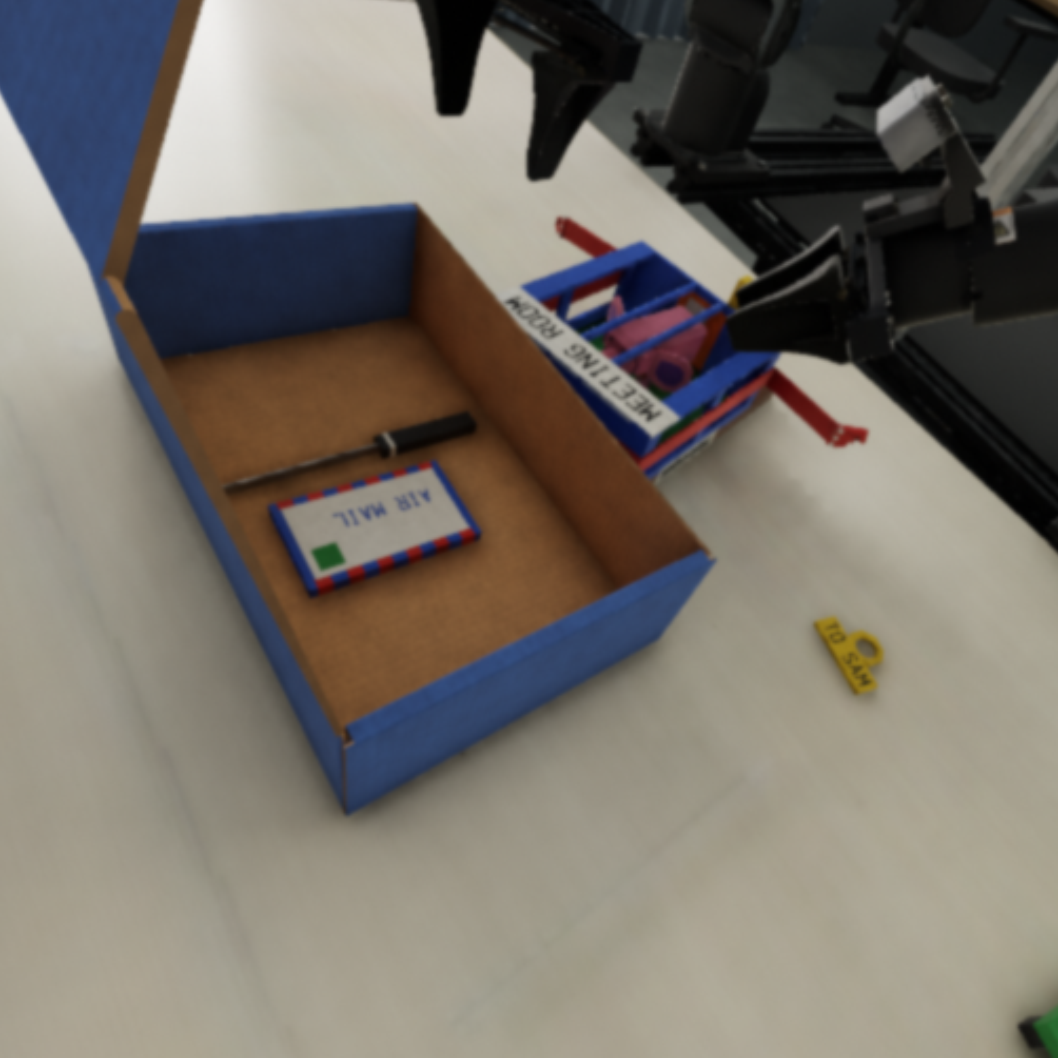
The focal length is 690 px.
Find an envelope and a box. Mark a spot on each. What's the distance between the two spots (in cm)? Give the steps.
Envelope: pixel (327, 523), depth ≈ 36.7 cm
Box: pixel (570, 521), depth ≈ 42.1 cm
Gap in the image plane ≈ 12.6 cm
Depth gap = 42.1 - 36.7 = 5.4 cm
Total distance = √(gap in the image plane² + depth gap²) = √(12.6² + 5.4²) = 13.7 cm
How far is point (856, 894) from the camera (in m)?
0.34
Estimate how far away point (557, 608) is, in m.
0.39
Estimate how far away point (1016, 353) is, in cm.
78.4
